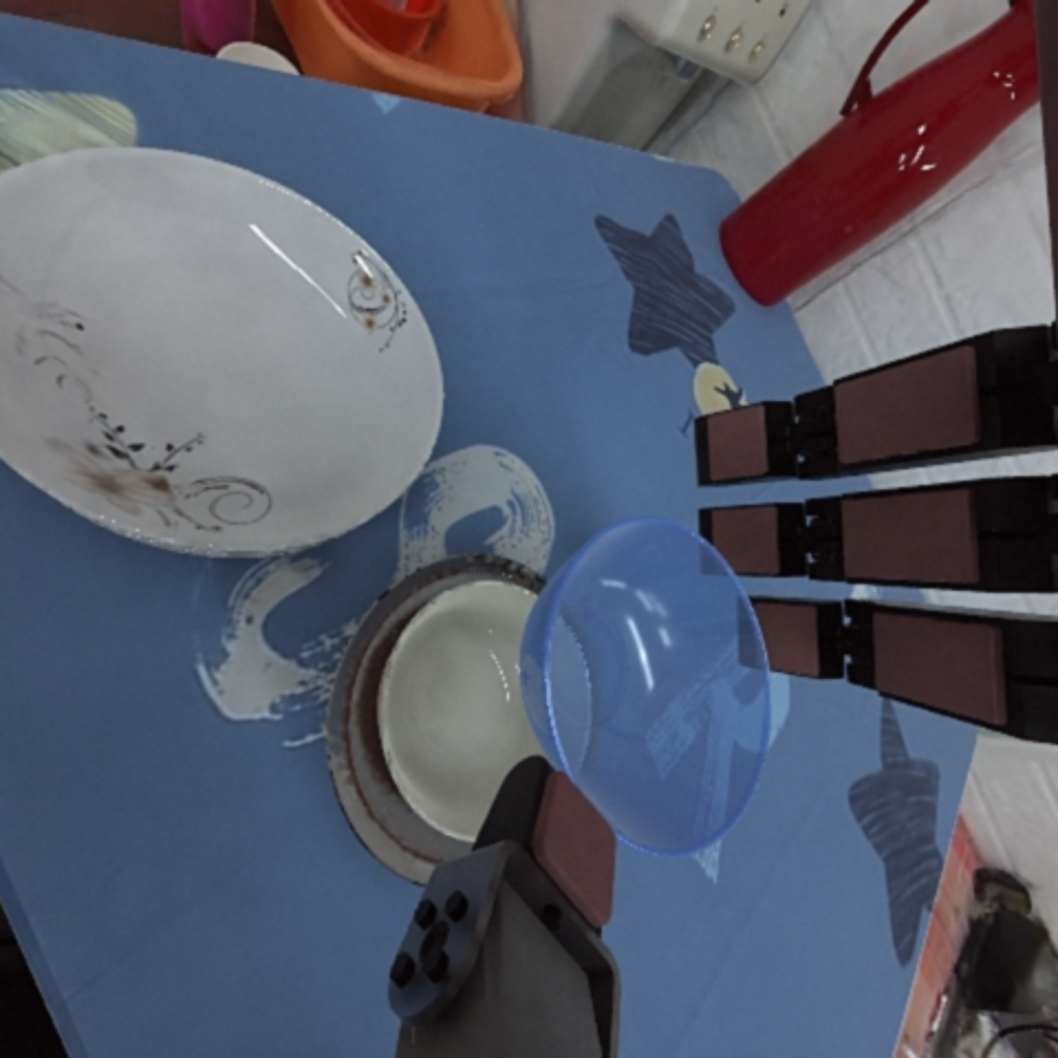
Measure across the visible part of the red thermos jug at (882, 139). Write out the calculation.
True span ≈ 12.9 cm
Opposite edges: (846, 99), (934, 196)
Span in pixels = √((934 − 846)² + (196 − 99)²) = 131 px
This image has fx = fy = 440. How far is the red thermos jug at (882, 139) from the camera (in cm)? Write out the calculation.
Distance from the camera = focal length × true span ÷ span in pixels = 440 × 12.9 ÷ 131 = 43.3 cm
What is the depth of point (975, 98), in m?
0.371
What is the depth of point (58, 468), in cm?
14.5
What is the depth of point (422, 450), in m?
0.208
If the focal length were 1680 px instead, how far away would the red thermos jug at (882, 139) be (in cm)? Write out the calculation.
Distance from the camera = focal length × true span ÷ span in pixels = 1680 × 12.9 ÷ 131 = 165.4 cm
